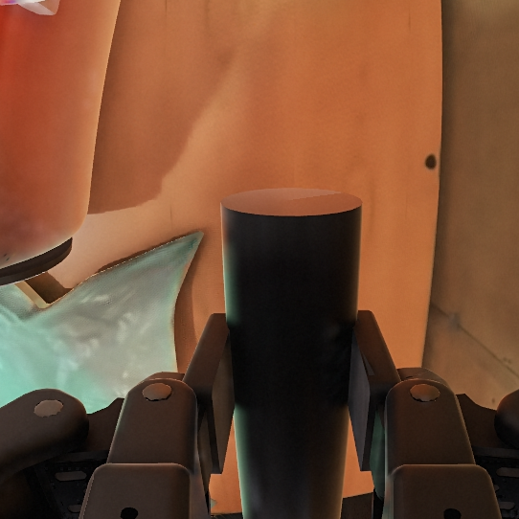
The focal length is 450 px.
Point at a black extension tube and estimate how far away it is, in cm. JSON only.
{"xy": [301, 326], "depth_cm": 9.0}
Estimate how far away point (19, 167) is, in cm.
13.2
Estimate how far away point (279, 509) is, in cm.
10.7
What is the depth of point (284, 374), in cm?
9.3
